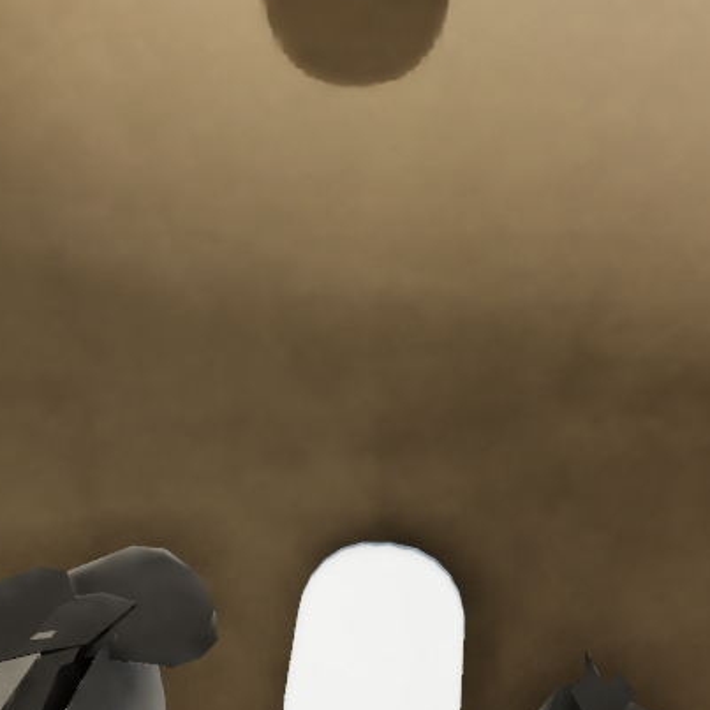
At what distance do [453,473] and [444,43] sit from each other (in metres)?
0.044

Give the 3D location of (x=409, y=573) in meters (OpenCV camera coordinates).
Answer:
(0.006, 0.023, 0.143)

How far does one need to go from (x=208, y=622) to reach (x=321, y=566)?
4.3 centimetres

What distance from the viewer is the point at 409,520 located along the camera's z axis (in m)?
0.144

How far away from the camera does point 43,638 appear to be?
0.098m

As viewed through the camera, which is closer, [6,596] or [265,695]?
[6,596]

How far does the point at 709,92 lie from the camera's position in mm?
129

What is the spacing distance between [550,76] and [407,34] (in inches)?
0.56

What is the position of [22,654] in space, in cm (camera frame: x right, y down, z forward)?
(-2.3, 2.1, 9.6)

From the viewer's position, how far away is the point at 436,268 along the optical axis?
0.136m

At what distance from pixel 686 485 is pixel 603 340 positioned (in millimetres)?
18

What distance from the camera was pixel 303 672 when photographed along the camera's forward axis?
148 mm

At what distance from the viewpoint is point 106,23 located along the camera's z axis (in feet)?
0.436

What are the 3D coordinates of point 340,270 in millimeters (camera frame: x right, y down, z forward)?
(-1, -8, 137)

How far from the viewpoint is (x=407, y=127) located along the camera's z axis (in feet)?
0.436

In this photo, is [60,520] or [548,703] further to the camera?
[60,520]

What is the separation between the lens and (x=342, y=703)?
0.486 ft

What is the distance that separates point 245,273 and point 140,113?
1.9 cm

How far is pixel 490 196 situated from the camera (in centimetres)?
13.4

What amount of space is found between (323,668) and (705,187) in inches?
2.53

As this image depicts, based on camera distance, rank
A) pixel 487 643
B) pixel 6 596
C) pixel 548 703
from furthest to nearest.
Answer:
pixel 487 643 > pixel 548 703 > pixel 6 596

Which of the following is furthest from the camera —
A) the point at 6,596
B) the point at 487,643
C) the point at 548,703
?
the point at 487,643
